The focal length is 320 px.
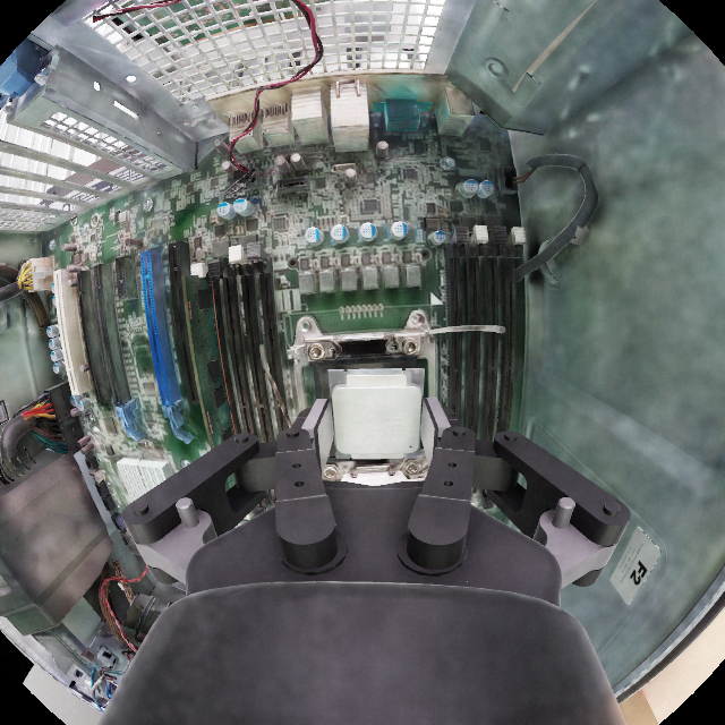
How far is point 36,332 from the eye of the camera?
15.0cm

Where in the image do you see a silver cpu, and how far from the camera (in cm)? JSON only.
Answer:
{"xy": [381, 400], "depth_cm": 14.8}

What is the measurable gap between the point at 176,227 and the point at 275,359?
0.314 feet

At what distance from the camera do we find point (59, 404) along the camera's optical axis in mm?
158

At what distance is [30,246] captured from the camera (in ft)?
0.440

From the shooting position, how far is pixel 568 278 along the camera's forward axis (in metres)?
0.122

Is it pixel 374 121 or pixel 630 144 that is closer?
pixel 630 144

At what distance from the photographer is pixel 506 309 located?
154 mm

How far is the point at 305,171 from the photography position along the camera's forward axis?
0.143 metres

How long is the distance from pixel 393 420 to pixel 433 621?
0.131 m

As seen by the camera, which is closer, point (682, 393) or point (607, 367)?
point (682, 393)

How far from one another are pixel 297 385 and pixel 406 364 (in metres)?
0.058

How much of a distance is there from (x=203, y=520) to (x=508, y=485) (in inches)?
3.96

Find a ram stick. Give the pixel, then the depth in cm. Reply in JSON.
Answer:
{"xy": [207, 330], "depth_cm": 14.6}

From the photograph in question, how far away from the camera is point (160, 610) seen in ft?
0.571

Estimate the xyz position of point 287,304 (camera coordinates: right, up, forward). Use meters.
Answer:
(-0.038, 0.030, 0.159)

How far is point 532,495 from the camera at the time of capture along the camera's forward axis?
83mm

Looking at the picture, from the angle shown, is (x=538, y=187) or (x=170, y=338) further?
(x=170, y=338)

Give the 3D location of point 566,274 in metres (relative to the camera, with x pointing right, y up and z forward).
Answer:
(0.093, 0.040, 0.122)
